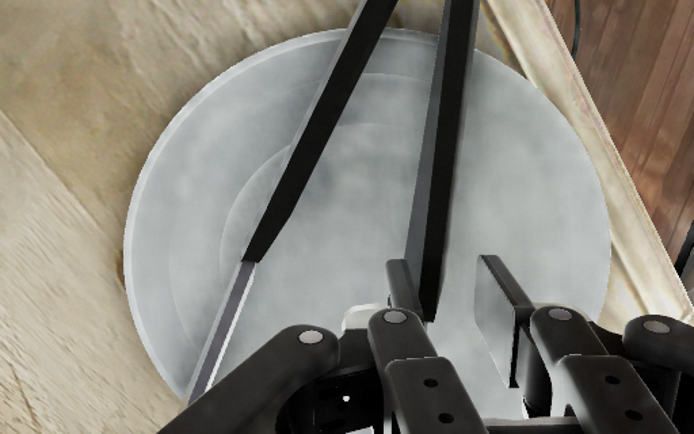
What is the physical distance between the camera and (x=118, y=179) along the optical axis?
200 mm

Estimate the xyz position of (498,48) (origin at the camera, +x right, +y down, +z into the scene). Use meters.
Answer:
(0.051, -0.057, 0.188)

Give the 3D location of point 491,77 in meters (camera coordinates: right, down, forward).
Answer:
(0.045, -0.044, 0.176)

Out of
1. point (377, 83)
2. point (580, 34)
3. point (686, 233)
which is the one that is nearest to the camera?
point (377, 83)

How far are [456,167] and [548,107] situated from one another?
40mm

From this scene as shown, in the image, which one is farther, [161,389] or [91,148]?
[161,389]

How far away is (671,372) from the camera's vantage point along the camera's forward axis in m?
0.11

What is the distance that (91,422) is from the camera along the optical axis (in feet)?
0.76

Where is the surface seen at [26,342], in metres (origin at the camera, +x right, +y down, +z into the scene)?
(-0.126, 0.049, 0.220)

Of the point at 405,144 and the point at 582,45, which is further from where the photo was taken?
the point at 582,45

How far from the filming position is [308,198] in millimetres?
199

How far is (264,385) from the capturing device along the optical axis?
0.10 m

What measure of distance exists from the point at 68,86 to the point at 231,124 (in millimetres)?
58

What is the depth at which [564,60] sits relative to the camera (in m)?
0.19

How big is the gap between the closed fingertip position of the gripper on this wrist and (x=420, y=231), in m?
0.02

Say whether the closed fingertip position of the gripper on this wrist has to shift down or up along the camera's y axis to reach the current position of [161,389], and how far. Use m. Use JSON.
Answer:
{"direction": "down", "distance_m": 0.049}

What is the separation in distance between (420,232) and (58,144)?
0.13m

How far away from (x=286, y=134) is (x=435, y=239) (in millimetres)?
62

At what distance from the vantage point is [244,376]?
10.4 centimetres

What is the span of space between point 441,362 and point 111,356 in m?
0.17

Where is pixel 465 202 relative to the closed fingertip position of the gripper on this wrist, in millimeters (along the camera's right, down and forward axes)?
(14, -26, 31)

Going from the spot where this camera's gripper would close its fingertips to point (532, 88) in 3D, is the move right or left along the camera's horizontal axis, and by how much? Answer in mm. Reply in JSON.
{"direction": "right", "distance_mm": 30}

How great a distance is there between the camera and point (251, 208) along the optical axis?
0.20m

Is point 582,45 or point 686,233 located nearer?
point 582,45

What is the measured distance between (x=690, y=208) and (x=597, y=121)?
45.91 inches

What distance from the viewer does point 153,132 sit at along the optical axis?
0.20 m

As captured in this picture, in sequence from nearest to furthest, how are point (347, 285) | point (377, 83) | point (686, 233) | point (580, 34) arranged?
point (377, 83)
point (347, 285)
point (580, 34)
point (686, 233)
